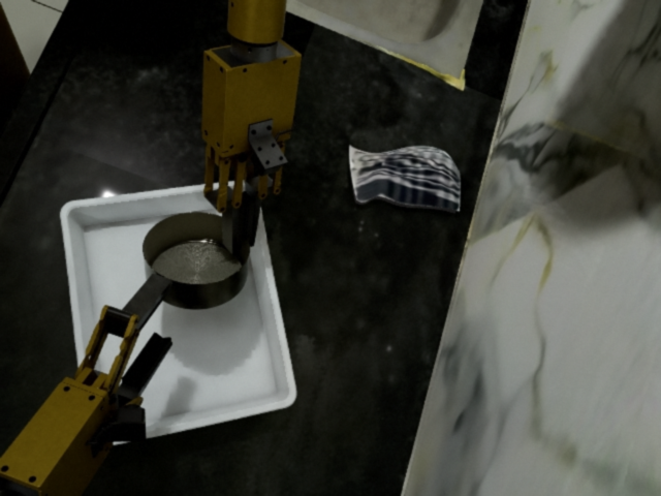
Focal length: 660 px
[request] camera to point (422,161) distance pls
I need it in m. No need to be exact. Format: JSON
[reply] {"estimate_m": 0.97}
[request] Point (10,57) nearer to the lens than point (349,13)? Format: JSON
[reply] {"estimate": true}
[request] does the camera sit more than 0.4 meters from point (357,199)
Format: JSON
[reply] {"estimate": true}
[request] When you look at this picture and think about how far things are from the camera, which would you say is nearer, point (432,22) or point (281,162)? Format: JSON
[reply] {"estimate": "point (281,162)"}
[request] Tell me the distance from the viewpoint to point (250,6). I need it in m. No need to be exact. Format: JSON
[reply] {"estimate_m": 0.56}
[request] What's the 3D distance point (422,161) to point (250,6) in m? No need to be exact. Format: JSON
[reply] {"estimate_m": 0.46}
[request] From point (281,162), how far is point (349,13) in m? No need to be exact. Format: JSON
[reply] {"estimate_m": 0.68}
